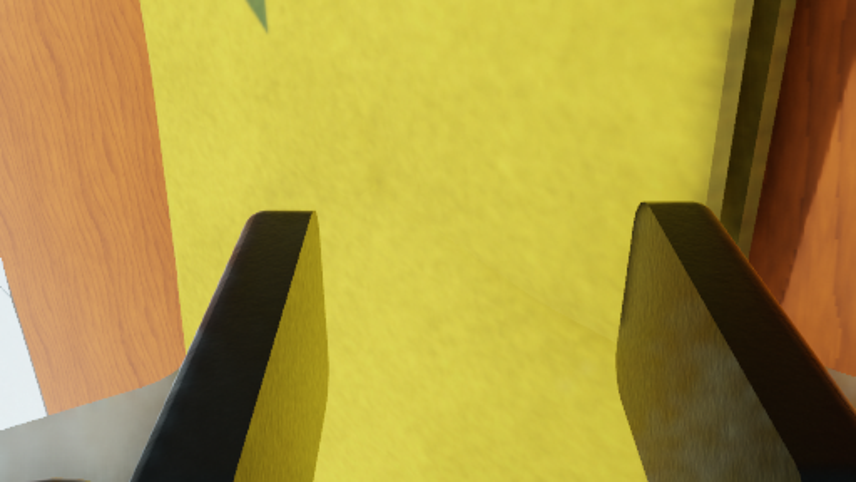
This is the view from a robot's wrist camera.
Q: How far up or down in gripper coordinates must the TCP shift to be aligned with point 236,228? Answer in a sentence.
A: It's 5.4 centimetres down in the gripper's frame.
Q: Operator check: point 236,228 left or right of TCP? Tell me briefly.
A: Left, no doubt.
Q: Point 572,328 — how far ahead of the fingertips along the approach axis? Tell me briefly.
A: About 4.6 centimetres, forward only.
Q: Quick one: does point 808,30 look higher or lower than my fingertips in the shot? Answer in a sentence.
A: Point 808,30 is higher in the shot.
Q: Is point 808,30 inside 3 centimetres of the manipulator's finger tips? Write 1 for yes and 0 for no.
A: 0
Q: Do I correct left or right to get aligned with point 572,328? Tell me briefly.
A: Right for point 572,328.
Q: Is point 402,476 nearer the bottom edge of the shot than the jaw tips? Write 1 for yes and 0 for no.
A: 1.
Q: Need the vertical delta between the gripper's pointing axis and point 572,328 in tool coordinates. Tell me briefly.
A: 3.7 centimetres down in the wrist view.
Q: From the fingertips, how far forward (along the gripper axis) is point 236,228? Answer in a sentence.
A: It's 11.8 centimetres.
